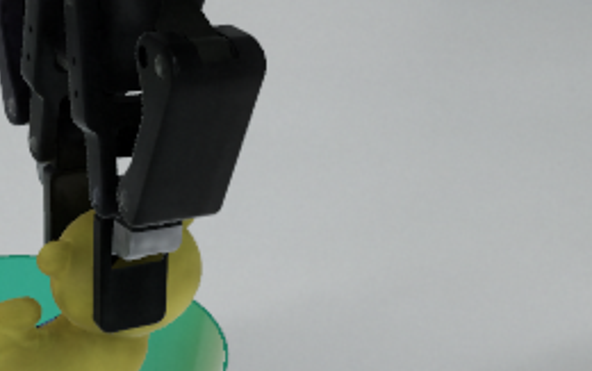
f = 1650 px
What's the camera depth reading for the surface at [85, 171]? Tell me briefly.
The depth of the surface at [85, 171] is 50.6 cm.
What's the camera depth reading for the surface at [563, 137]? Tell me briefly.
The depth of the surface at [563, 137] is 100.2 cm.
What's the camera depth reading for the surface at [272, 5]? Tell me briefly.
The depth of the surface at [272, 5] is 122.6 cm.
What's the camera depth reading for the surface at [149, 121]? Tell me briefly.
The depth of the surface at [149, 121] is 42.9 cm.
What's the camera depth reading for the surface at [381, 165]? Tell me briefly.
The depth of the surface at [381, 165] is 94.9 cm.
What's the camera depth reading for the surface at [324, 201]? Tell me briefly.
The depth of the surface at [324, 201] is 89.7 cm.
